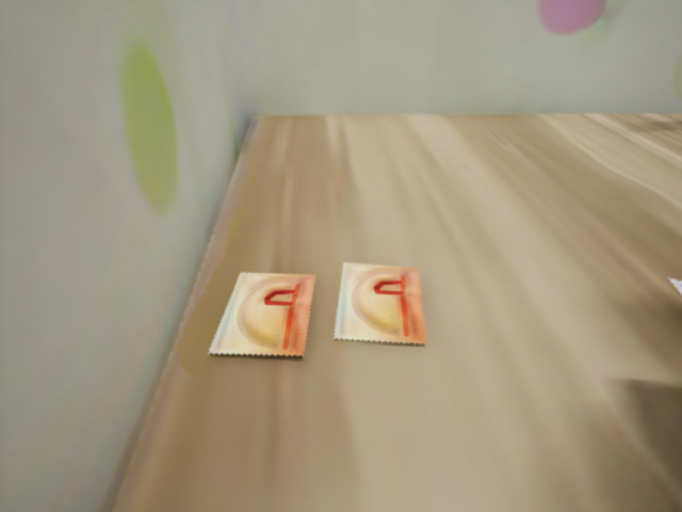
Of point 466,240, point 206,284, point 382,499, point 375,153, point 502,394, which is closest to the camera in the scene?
point 382,499

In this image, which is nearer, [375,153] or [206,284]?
[206,284]

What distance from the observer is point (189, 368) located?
118mm

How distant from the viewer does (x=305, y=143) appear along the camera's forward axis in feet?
0.896

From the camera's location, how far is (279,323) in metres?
0.131

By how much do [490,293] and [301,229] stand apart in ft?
0.290

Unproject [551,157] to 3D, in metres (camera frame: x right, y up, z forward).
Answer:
(0.142, 0.067, 0.258)

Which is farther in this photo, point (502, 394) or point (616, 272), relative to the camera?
point (616, 272)

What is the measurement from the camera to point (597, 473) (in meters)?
0.095

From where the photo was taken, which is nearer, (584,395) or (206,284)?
(584,395)

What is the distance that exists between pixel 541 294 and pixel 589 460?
0.209 ft

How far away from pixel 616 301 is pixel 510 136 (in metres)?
0.184

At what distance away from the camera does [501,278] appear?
0.506ft

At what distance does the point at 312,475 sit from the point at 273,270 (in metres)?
0.082

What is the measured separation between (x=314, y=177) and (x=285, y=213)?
4.5 centimetres

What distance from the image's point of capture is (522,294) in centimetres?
14.7

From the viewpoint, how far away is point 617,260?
0.542 ft

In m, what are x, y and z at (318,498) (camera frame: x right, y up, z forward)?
(-0.005, -0.057, 0.089)

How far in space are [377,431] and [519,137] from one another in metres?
0.263

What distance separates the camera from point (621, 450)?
0.099m

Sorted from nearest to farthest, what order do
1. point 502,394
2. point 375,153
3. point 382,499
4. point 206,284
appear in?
point 382,499, point 502,394, point 206,284, point 375,153

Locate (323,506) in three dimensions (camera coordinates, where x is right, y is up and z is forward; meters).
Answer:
(-0.004, -0.058, 0.088)

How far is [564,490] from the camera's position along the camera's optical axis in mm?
91
